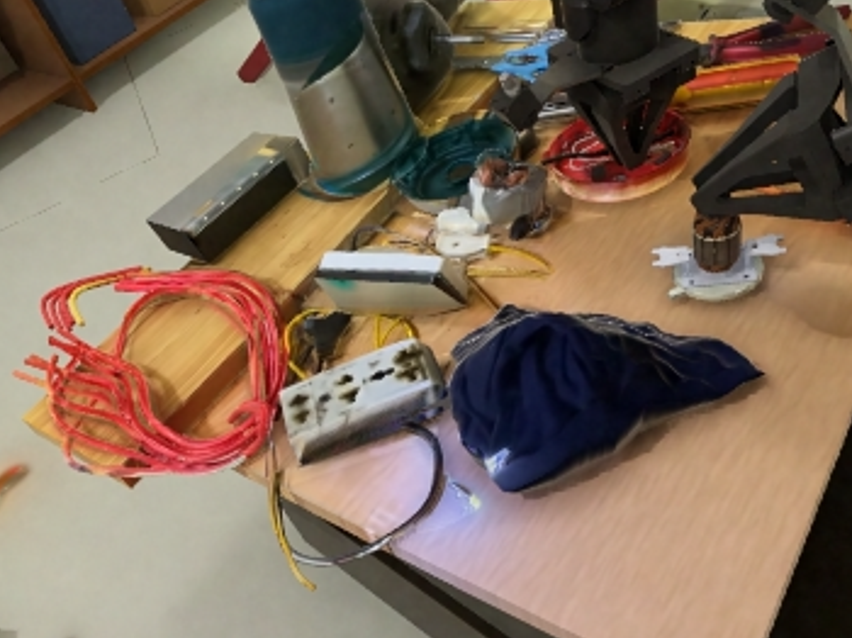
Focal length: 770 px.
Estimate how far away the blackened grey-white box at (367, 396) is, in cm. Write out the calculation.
True size ~ 11.0 cm
Edges: (287, 429), (440, 368)
Apparent size = sqrt((440 - 287)**2 + (429 - 368)**2) = 165 px
Distance from the camera = focal length * true size / apparent size = 770 * 11.0 / 165 = 51.3 cm
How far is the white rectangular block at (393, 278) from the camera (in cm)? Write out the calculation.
True size ~ 11.6 cm
Edges: (314, 278), (461, 278)
Apparent size = 461 - 314 = 147 px
Distance from the camera = focal length * true size / apparent size = 770 * 11.6 / 147 = 60.8 cm
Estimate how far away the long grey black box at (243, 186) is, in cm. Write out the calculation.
True size ~ 16.4 cm
Edges: (167, 249), (300, 141)
Apparent size = sqrt((300 - 167)**2 + (249 - 141)**2) = 171 px
Distance from the camera = focal length * true size / apparent size = 770 * 16.4 / 171 = 73.8 cm
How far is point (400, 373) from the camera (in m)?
0.514
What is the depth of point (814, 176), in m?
0.419
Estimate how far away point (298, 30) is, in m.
0.624
